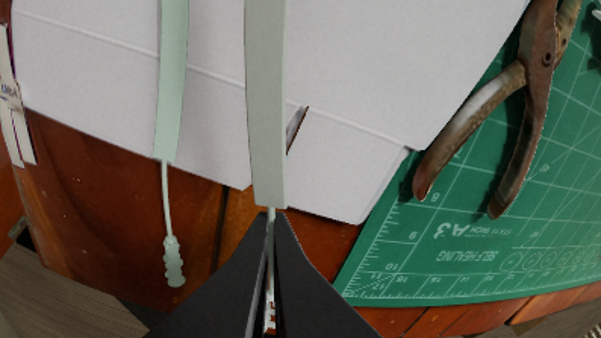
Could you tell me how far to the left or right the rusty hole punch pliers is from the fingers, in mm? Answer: Something like 105mm to the right.
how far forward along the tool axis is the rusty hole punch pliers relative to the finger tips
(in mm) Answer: Around 18mm forward.
